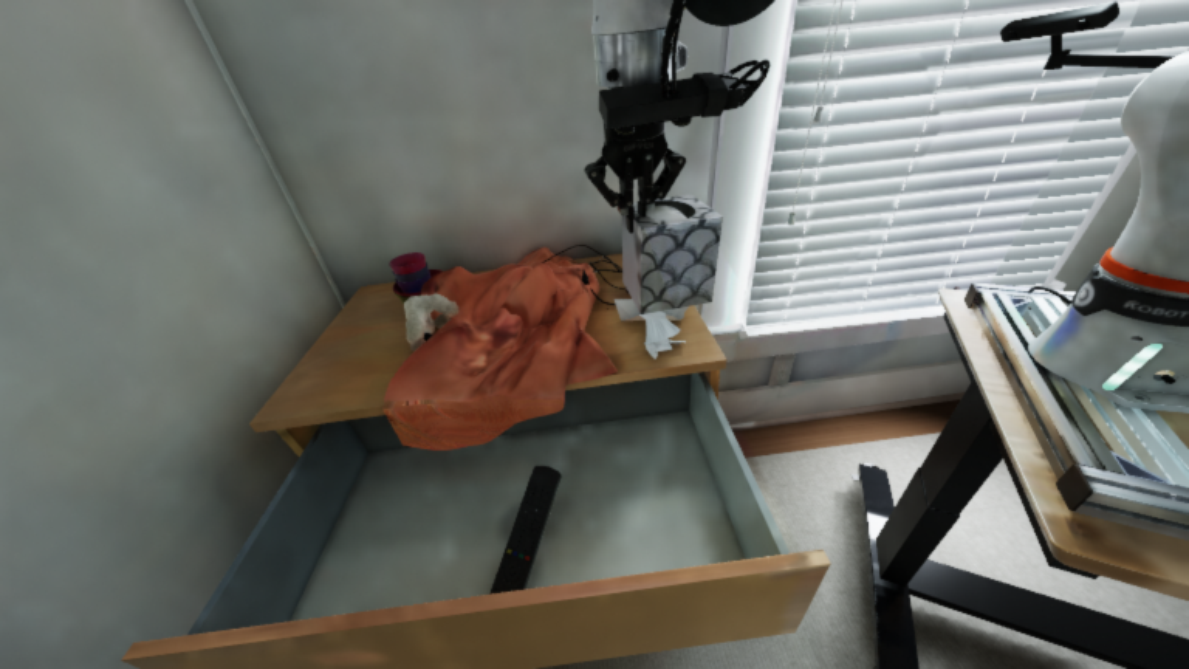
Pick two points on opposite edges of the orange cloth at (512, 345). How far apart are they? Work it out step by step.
True size ≈ 35.3 cm
Edge pixels: (396, 371), (585, 329)
Apparent size = √((585 - 396)² + (371 - 329)²) = 194 px
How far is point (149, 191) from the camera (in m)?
0.62
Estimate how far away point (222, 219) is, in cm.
74.6
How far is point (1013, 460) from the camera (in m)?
0.53
